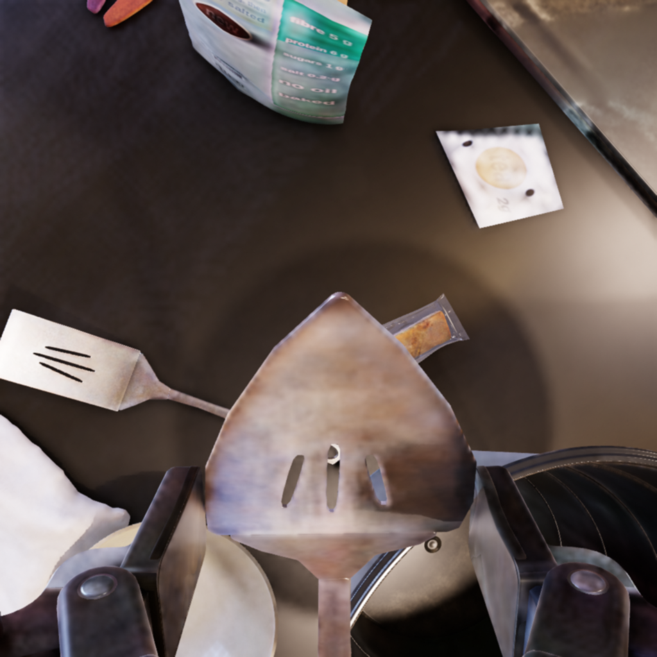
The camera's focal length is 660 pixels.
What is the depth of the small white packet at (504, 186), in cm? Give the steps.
True span: about 8.2 cm
Opposite edges: (487, 128), (514, 219)
Apparent span = sqrt((514 - 487)^2 + (219 - 128)^2) = 95 px
Distance from the camera = focal length * true span / apparent span = 660 * 8.2 / 95 = 57.0 cm
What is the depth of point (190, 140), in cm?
54.3
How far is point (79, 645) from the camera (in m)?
0.088
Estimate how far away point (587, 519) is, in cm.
48.6
